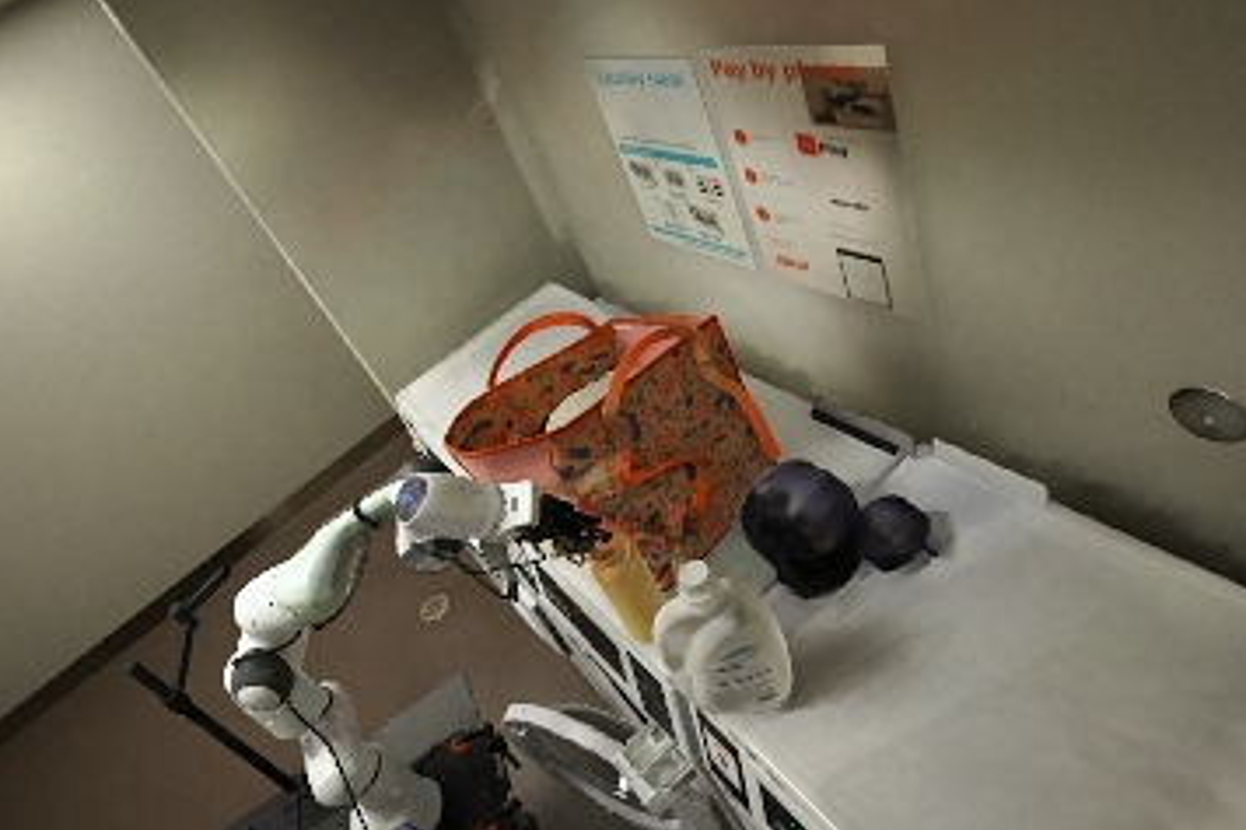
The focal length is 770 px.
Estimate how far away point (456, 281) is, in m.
2.538
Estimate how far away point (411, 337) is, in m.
2.525
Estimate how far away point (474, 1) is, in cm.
220.1
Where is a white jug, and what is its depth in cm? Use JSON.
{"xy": [747, 639], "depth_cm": 111.0}
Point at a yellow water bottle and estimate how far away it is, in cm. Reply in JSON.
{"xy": [621, 590], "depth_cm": 128.8}
